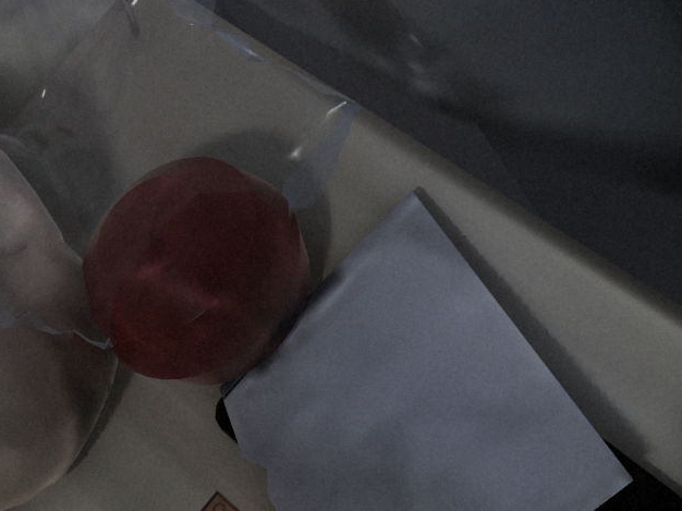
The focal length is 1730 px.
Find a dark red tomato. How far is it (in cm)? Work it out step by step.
Location: (257, 288)
Edge pixels: (149, 377), (280, 212)
Span in pixels = sqrt((280 - 149)^2 + (377 - 212)^2) = 211 px
Real span: about 7.3 cm
Distance from the camera = focal length * real span / span in pixels = 1730 * 7.3 / 211 = 59.9 cm
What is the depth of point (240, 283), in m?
0.584
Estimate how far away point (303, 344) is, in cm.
61.1
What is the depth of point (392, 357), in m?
0.587
